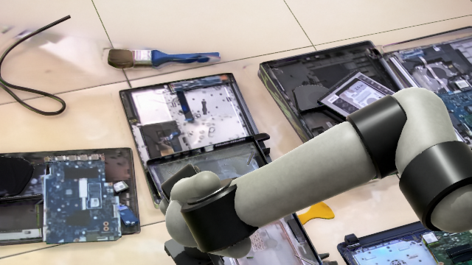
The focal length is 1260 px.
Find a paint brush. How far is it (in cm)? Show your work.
Position in the image: (127, 62)
Edges: (107, 58), (208, 61)
Span in pixels = √((208 - 107)² + (61 - 58)²) = 101 px
True span ≈ 20.3 cm
Distance = focal length × true span / span in pixels = 1260 × 20.3 / 101 = 253.2 cm
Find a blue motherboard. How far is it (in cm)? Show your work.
Position in the image: (80, 192)
Edges: (44, 200), (118, 196)
Span in pixels = √((118 - 44)² + (200 - 196)²) = 74 px
True span ≈ 13.0 cm
Distance = focal length × true span / span in pixels = 1260 × 13.0 / 74 = 221.4 cm
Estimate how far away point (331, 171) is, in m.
1.496
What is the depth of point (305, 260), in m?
2.138
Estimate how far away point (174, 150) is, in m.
2.326
